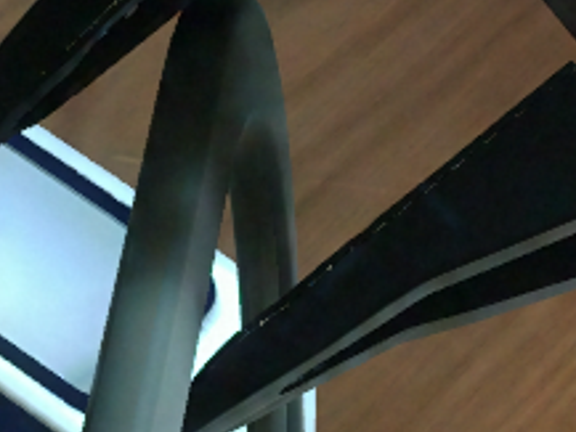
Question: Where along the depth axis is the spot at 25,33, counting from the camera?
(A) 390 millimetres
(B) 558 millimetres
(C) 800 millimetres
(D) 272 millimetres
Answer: B

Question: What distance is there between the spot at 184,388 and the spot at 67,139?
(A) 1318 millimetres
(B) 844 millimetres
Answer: B

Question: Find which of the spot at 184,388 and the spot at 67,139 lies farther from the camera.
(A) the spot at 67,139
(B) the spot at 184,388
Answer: A

